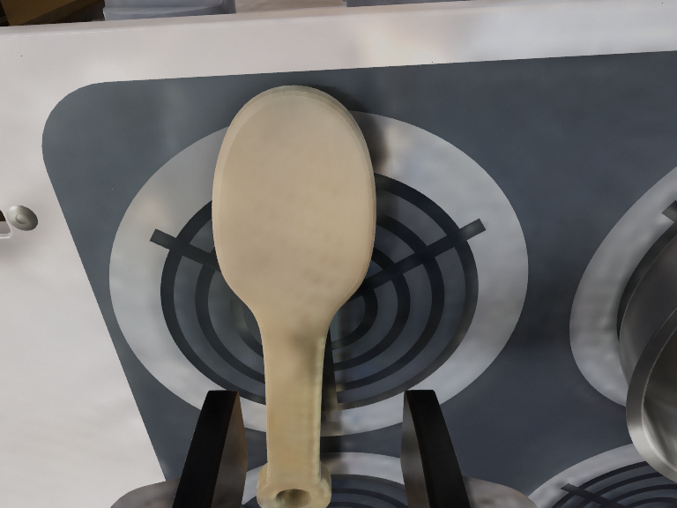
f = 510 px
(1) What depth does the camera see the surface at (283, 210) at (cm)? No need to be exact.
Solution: 12 cm, roughly.
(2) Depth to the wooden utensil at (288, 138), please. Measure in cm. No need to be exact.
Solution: The wooden utensil at (288, 138) sits about 11 cm away.
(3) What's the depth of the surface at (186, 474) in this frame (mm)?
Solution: Around 92 mm.
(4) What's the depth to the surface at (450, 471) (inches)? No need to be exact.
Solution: About 4 in.
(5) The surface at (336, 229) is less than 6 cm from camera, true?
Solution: No.
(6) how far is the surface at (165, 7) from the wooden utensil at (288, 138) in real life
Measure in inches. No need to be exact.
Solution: About 3 in apart.
